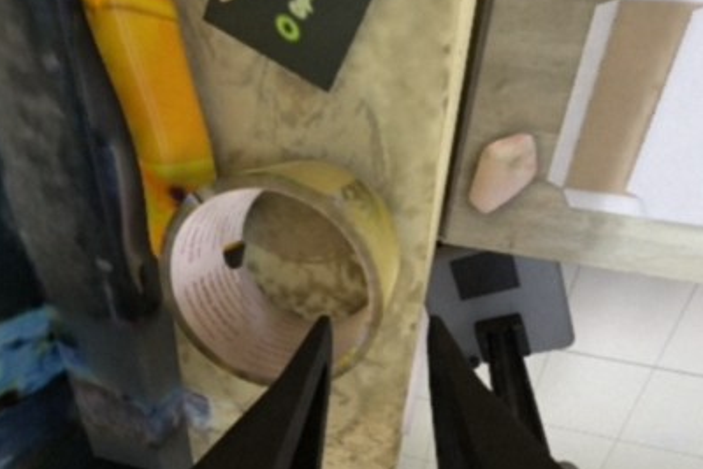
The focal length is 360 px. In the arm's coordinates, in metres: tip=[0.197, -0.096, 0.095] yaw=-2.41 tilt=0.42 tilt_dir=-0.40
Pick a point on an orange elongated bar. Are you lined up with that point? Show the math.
Orange elongated bar: pixel (137, 27)
Spot straight below the gripper: (401, 270)
Offset right in the image ≈ -0.091 m
Offset up in the image ≈ 0.096 m
Image right, in the arm's axes = (cos(yaw), sin(yaw)) = (cos(-2.41), sin(-2.41)) = (-0.744, -0.668)
Image up, in the arm's axes = (-sin(yaw), cos(yaw)) = (0.668, -0.744)
Move = offset right * image right + offset up * image up = -0.091 * (-0.744, -0.668) + 0.096 * (0.668, -0.744) = (0.132, -0.011) m
Goal = tip + move = (0.197, -0.096) + (0.132, -0.011) = (0.329, -0.107) m
Distance to move = sqrt(0.132^2 + (-0.011)^2) = 0.132 m
Lined up (within 0.02 m)? 0.132 >= 0.02, so no
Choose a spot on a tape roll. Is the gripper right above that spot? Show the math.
Tape roll: pixel (190, 241)
Spot straight below the gripper: (401, 270)
Offset right in the image ≈ -0.077 m
Offset up in the image ≈ 0.023 m
Image right, in the arm's axes = (cos(yaw), sin(yaw)) = (cos(-2.41), sin(-2.41)) = (-0.744, -0.668)
Image up, in the arm's axes = (-sin(yaw), cos(yaw)) = (0.668, -0.744)
Move = offset right * image right + offset up * image up = -0.077 * (-0.744, -0.668) + 0.023 * (0.668, -0.744) = (0.073, 0.034) m
Goal = tip + move = (0.197, -0.096) + (0.073, 0.034) = (0.270, -0.062) m
Distance to move = sqrt(0.073^2 + 0.034^2) = 0.081 m
Lined up (within 0.02 m)? 0.081 >= 0.02, so no
